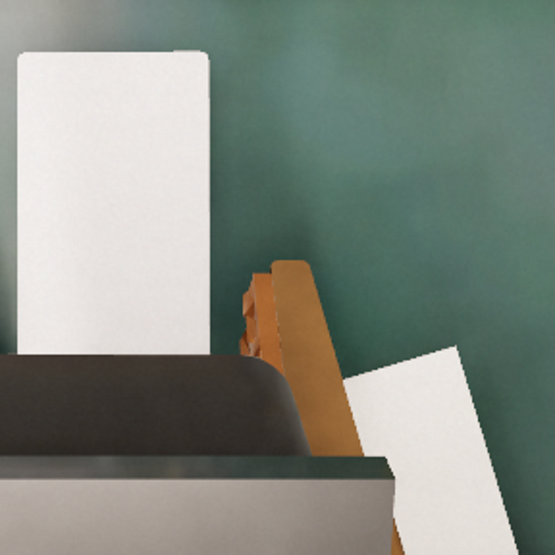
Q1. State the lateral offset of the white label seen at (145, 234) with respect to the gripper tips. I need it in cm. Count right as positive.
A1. 0.4

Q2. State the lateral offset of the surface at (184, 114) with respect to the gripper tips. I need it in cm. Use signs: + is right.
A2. 0.9

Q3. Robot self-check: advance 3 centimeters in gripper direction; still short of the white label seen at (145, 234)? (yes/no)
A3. no

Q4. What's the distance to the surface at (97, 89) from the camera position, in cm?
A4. 14.8

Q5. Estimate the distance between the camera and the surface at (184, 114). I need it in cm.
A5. 14.8

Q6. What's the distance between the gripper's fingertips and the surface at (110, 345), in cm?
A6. 1.3

